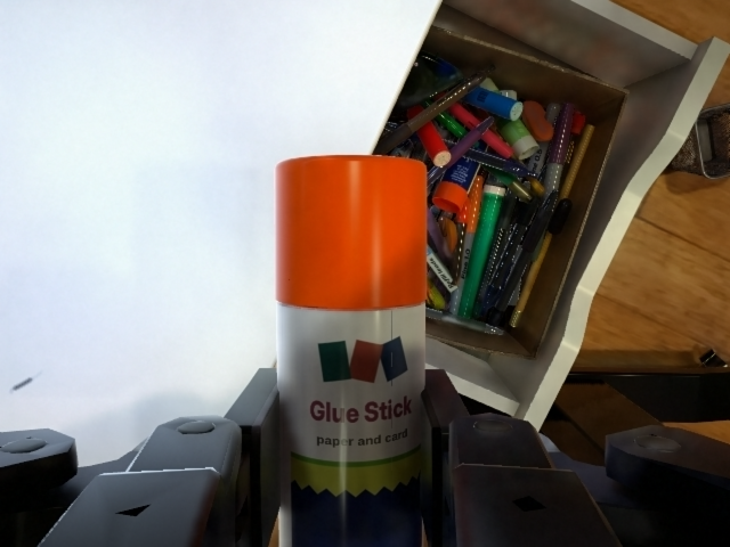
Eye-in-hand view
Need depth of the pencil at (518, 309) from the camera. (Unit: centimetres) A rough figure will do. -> 50cm.
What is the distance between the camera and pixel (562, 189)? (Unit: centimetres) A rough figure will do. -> 49cm.
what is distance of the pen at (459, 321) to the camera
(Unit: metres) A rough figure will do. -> 0.48m.
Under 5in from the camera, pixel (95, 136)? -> Nope.
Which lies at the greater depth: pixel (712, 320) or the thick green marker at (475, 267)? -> Pixel (712, 320).
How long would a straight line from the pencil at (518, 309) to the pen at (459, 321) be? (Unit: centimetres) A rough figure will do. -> 6cm.
